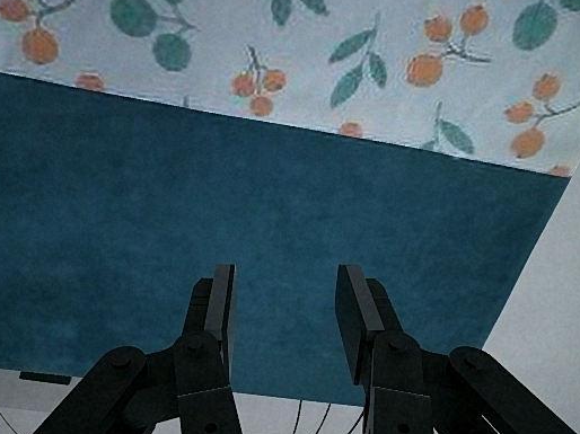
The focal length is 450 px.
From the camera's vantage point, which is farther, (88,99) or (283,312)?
(283,312)

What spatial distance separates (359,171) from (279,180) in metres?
0.076

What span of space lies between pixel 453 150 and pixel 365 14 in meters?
0.147

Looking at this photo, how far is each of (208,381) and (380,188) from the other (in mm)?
359

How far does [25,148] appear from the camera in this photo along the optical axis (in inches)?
15.83

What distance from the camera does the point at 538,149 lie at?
1.420ft

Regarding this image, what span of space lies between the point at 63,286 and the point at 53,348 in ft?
0.317

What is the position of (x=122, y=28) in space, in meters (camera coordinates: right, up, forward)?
(-0.136, 0.152, 0.363)

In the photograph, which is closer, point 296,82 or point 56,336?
point 296,82

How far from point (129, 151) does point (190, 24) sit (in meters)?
0.125

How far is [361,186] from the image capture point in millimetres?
440

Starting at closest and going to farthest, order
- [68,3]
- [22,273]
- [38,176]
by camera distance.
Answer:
1. [68,3]
2. [38,176]
3. [22,273]

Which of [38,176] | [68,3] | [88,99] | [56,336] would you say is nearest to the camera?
[68,3]

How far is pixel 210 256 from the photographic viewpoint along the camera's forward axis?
466mm

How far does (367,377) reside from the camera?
0.126 metres

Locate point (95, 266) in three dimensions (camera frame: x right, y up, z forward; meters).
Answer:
(-0.208, -0.053, 0.463)

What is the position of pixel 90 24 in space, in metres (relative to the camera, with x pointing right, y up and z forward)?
(-0.161, 0.155, 0.360)

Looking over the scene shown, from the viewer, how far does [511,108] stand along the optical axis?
414 millimetres

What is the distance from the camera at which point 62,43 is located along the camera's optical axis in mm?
365

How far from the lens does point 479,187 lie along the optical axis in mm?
448

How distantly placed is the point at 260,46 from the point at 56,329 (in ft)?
1.266

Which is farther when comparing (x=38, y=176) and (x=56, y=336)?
(x=56, y=336)

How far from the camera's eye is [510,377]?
112 millimetres
